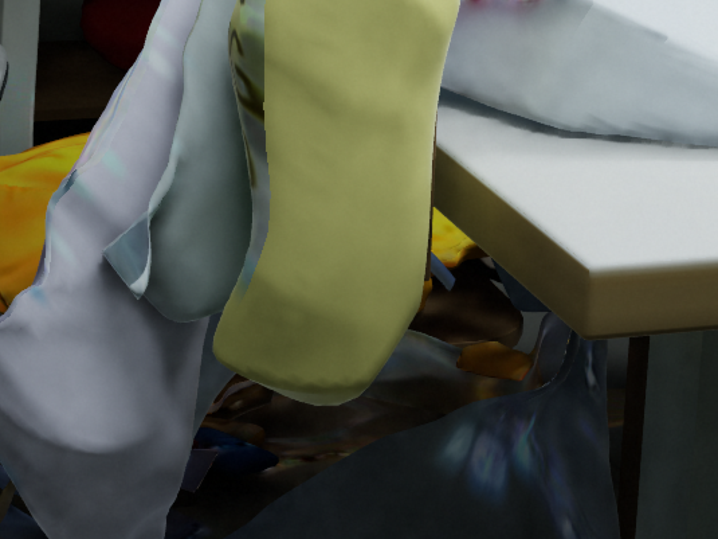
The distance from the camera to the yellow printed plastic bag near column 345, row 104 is one hundred thirty-two centimetres.
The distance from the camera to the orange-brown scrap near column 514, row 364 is two hundred centimetres.
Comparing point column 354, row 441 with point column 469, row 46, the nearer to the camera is point column 469, row 46.
